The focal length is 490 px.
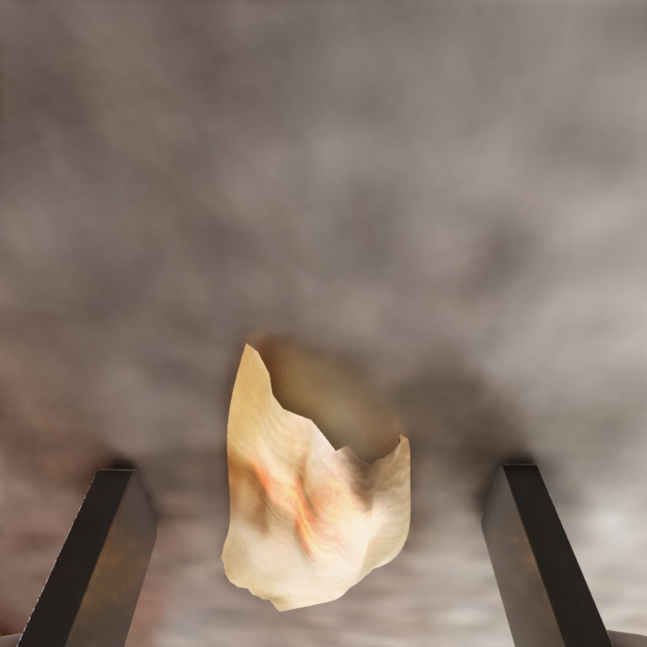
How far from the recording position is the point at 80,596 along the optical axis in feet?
0.239

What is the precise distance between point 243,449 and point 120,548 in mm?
27

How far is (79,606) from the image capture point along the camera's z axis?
0.072 metres

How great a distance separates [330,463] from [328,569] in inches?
1.22

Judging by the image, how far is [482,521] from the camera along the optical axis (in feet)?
0.341

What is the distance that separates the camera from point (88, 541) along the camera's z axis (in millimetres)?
80

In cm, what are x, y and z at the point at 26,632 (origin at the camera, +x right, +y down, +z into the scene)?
(-4.1, 4.3, 6.9)

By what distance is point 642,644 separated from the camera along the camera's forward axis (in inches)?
2.76

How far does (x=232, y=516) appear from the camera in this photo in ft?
0.336

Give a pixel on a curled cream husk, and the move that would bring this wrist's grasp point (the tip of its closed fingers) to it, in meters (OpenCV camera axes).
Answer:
(368, 510), offset (0.009, 0.001, -0.019)

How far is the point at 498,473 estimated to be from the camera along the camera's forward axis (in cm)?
9.4

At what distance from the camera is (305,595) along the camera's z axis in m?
0.104

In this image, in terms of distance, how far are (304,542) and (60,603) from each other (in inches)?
1.56

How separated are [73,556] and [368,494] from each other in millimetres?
48

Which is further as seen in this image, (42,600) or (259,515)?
(259,515)

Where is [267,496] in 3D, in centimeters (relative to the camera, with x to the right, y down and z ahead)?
(-1.0, 3.1, 9.0)

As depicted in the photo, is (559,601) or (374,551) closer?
(559,601)
